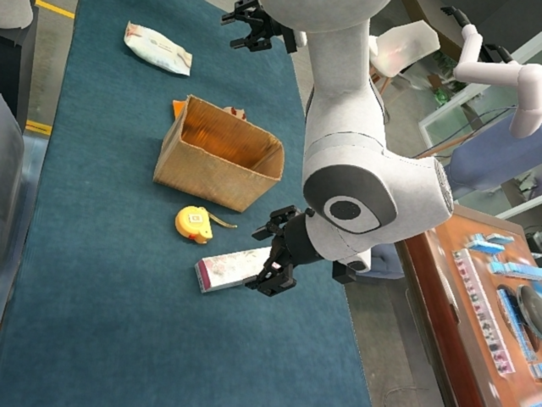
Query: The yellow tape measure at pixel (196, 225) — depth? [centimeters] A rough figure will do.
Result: 73 cm
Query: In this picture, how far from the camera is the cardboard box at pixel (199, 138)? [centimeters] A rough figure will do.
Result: 83 cm
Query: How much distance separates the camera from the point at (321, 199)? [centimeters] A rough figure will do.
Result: 37 cm
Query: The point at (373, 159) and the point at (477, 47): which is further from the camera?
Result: the point at (477, 47)
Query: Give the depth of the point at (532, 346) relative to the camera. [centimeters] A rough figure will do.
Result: 136 cm
